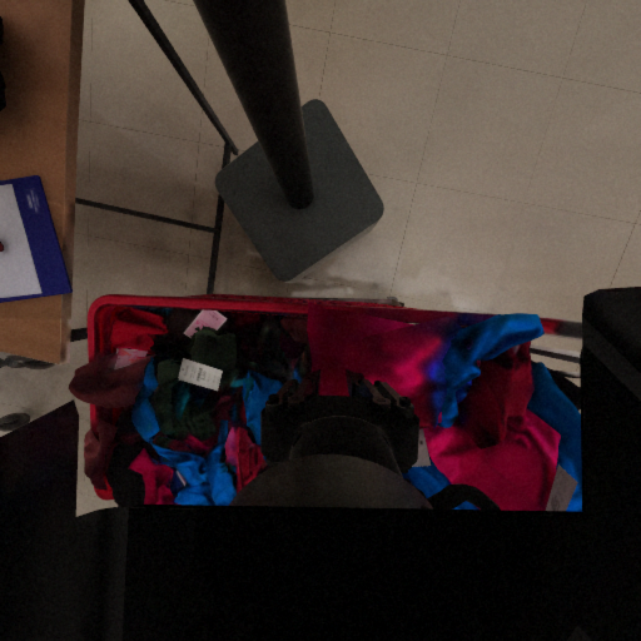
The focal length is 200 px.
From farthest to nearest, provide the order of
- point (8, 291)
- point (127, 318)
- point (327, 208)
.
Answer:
point (327, 208), point (8, 291), point (127, 318)

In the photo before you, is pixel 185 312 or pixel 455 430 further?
pixel 185 312

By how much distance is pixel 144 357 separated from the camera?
0.427m

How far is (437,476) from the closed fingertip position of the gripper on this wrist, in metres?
0.193

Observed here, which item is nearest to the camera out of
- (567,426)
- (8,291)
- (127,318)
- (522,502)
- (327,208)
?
(522,502)

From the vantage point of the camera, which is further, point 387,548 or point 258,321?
point 258,321

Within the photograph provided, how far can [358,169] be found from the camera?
87.6cm

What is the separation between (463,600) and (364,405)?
0.412 ft

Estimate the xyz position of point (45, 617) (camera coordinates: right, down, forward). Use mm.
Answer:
(-15, 17, 11)

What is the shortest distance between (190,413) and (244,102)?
25.00 inches

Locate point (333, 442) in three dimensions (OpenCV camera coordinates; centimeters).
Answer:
(0.5, 4.6, 7.6)

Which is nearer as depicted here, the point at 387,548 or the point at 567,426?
the point at 387,548

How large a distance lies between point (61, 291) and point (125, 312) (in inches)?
7.03

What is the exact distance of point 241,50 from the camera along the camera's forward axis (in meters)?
0.311

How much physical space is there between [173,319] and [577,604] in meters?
0.528

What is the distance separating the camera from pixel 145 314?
41.2 centimetres

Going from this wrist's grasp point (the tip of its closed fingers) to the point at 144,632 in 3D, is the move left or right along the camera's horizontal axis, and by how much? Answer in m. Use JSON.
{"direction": "left", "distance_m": 0.027}

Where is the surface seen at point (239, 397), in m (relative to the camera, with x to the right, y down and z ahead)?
(-0.174, 0.166, 0.441)

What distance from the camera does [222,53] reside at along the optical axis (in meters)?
0.327

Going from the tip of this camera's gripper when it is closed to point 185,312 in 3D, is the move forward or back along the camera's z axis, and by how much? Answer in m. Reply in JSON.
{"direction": "forward", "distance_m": 0.185}

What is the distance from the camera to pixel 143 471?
1.264 feet

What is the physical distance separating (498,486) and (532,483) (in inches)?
1.23

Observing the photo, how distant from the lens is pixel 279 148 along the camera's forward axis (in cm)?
52.3

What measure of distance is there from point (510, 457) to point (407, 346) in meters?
0.173

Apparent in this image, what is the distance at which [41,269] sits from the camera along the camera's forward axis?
16.81 inches

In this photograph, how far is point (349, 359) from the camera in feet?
0.867

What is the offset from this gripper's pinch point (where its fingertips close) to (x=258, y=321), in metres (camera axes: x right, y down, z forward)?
(-0.147, -0.058, 0.198)
